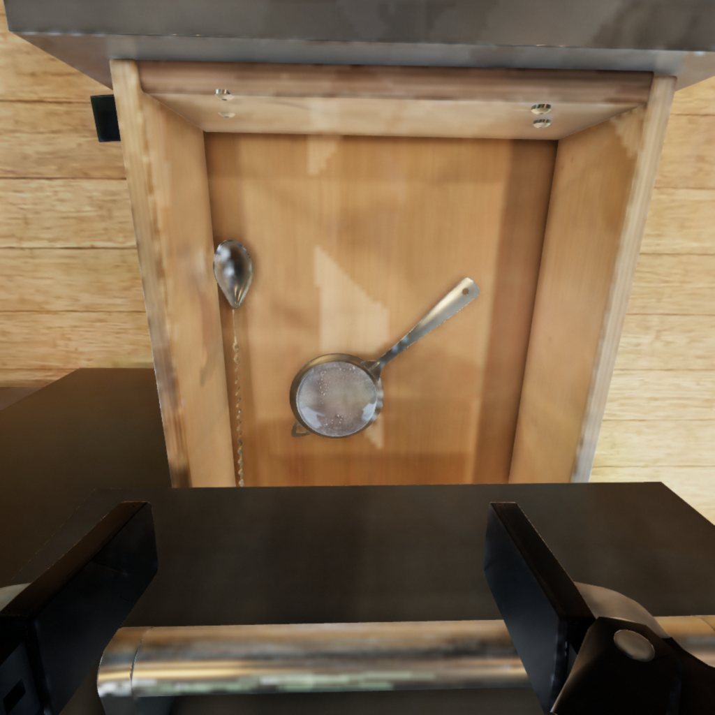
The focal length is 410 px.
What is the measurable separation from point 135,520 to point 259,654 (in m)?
0.046

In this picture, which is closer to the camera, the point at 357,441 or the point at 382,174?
the point at 382,174

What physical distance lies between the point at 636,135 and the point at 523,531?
21.4cm

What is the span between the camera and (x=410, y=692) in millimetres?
126

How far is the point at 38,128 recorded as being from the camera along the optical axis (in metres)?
0.798

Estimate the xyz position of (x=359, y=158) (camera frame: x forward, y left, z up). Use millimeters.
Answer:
(283, -2, 137)

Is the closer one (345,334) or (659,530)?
(659,530)

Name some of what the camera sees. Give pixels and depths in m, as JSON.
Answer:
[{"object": "spoon", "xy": [228, 255], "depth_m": 0.288}, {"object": "metal strainer", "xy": [320, 392], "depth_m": 0.320}]

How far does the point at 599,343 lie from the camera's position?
23.5cm

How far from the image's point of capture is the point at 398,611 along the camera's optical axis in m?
0.153

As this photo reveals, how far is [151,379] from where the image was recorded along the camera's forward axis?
786mm

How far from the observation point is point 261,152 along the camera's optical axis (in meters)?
0.281

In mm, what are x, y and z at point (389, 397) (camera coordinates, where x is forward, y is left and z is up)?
(339, -26, -33)

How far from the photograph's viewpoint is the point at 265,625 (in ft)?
0.363

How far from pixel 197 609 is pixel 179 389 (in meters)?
0.121

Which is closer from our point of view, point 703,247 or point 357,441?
point 357,441

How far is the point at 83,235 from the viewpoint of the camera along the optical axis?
862 mm

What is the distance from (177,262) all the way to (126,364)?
845 millimetres
